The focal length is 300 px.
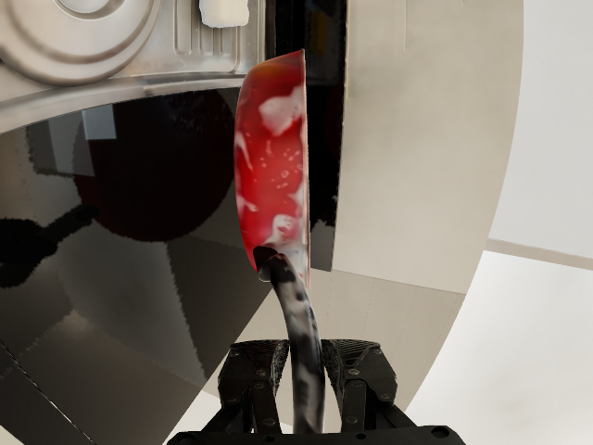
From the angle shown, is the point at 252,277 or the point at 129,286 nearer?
the point at 129,286

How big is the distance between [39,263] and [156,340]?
168 mm

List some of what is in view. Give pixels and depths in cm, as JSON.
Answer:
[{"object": "frying pan", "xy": [266, 109], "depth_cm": 20.2}]

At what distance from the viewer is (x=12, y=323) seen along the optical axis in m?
0.12

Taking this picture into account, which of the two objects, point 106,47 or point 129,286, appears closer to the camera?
point 106,47

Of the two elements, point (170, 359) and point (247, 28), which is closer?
point (170, 359)

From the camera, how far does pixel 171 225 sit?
0.941ft

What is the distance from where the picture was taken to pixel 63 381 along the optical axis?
16.4 centimetres

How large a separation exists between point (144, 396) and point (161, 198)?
0.22 meters

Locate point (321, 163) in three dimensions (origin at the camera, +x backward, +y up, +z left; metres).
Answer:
(-0.558, 0.113, -0.049)

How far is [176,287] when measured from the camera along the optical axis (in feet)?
1.01

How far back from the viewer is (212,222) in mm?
359

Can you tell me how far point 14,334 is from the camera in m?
0.13

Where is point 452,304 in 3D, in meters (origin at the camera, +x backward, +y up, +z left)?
(-0.600, -0.189, -0.360)

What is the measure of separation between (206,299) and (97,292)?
0.18 m

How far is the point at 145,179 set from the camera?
241 mm

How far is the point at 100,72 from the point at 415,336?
79.1cm

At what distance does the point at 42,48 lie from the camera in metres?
0.12
